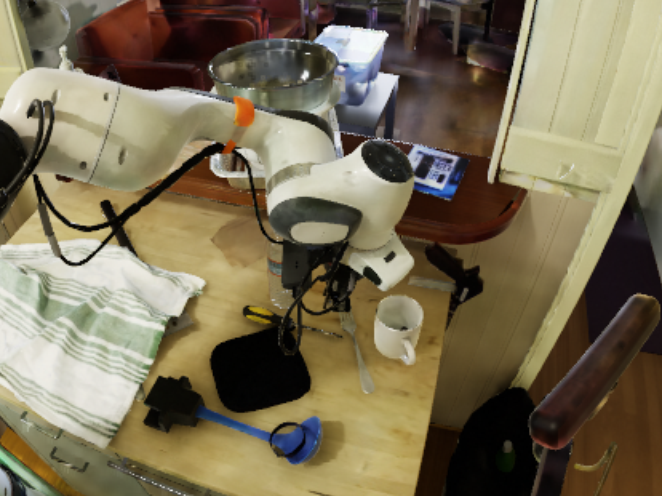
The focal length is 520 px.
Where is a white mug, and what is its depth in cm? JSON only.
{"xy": [384, 328], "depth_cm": 86.6}
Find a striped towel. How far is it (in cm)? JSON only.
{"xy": [64, 322], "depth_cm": 94.6}
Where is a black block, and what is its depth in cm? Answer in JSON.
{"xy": [183, 410], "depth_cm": 79.7}
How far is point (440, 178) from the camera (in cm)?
106.8
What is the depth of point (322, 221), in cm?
59.9
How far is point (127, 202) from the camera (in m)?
1.269
